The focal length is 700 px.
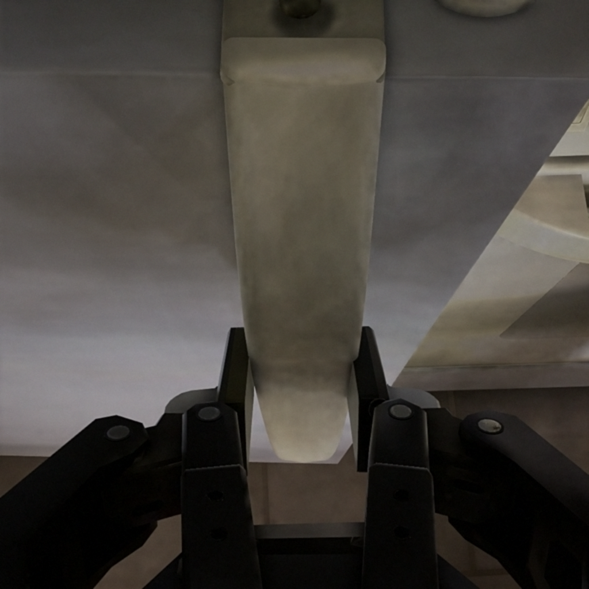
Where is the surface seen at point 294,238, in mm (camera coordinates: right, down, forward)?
(0, -11, 137)

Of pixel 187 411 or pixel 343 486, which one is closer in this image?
pixel 187 411

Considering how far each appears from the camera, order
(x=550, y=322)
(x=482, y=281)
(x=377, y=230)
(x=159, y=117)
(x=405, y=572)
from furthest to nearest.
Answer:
(x=550, y=322) > (x=482, y=281) > (x=377, y=230) > (x=159, y=117) > (x=405, y=572)

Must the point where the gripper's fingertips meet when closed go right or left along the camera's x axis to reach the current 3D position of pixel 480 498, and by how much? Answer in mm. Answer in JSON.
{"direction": "right", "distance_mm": 36}

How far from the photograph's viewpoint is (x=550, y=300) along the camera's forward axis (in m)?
0.611

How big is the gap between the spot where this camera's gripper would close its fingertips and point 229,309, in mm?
69

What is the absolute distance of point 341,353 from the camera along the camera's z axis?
0.549 ft

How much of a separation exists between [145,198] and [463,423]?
90 mm

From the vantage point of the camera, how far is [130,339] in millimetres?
306

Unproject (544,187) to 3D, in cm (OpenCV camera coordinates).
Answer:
(13.4, -5.7, 37.4)

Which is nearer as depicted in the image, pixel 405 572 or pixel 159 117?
pixel 405 572

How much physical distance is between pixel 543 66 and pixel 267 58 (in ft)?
0.155

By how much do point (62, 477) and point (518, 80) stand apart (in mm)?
110

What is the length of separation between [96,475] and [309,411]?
8.2cm

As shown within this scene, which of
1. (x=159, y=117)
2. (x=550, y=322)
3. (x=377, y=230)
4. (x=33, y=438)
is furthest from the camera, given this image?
(x=33, y=438)

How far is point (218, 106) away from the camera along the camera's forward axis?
0.424 ft

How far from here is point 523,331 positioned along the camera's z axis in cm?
71.5

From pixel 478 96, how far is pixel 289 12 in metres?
0.037

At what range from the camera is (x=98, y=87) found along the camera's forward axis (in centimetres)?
12.4

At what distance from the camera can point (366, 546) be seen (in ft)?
0.371

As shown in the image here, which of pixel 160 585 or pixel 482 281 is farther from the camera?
pixel 482 281

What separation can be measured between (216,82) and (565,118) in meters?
0.065

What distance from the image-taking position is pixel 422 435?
0.142 meters

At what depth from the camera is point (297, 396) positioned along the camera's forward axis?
0.626 ft

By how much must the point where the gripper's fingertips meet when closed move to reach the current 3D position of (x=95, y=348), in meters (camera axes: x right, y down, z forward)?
(-0.094, 0.008, 0.128)

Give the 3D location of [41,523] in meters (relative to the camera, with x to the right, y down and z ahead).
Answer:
(-0.045, 0.040, 0.123)

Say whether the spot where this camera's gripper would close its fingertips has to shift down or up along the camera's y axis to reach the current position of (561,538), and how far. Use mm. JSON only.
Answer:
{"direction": "down", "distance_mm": 27}
